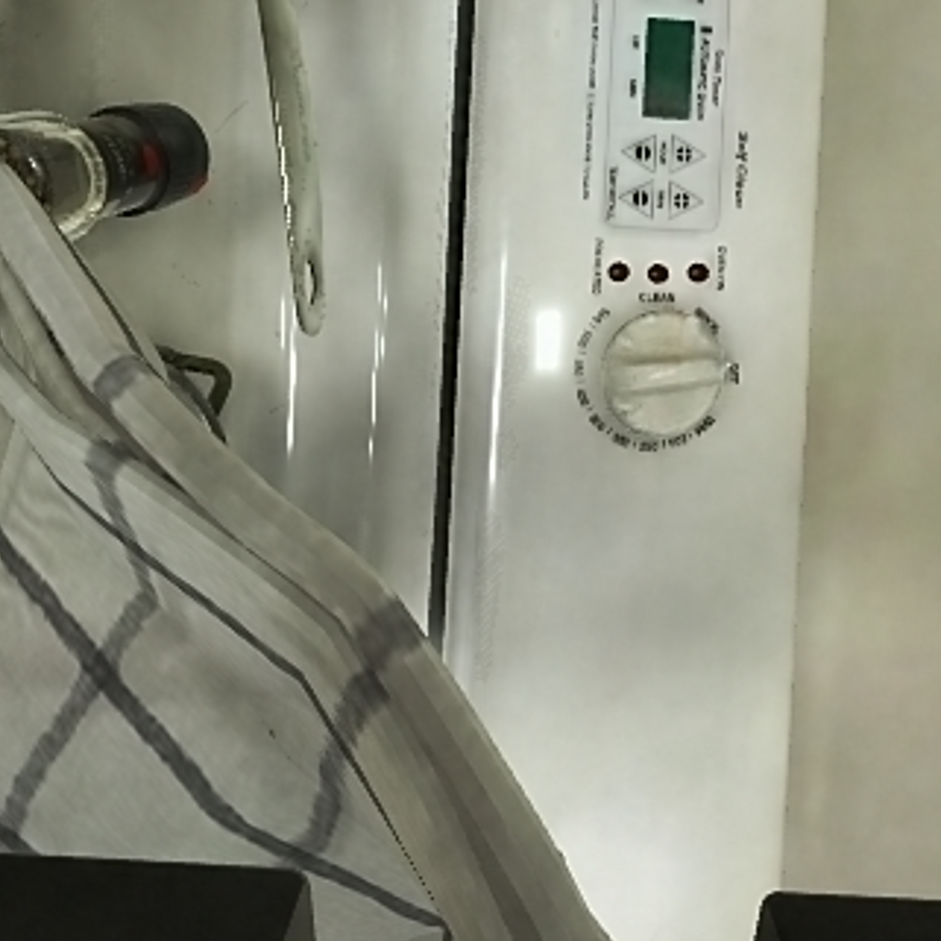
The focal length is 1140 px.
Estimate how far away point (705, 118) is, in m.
0.507
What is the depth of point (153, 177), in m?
0.421
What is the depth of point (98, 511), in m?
0.141
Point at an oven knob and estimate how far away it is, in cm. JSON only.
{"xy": [672, 362], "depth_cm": 48.2}
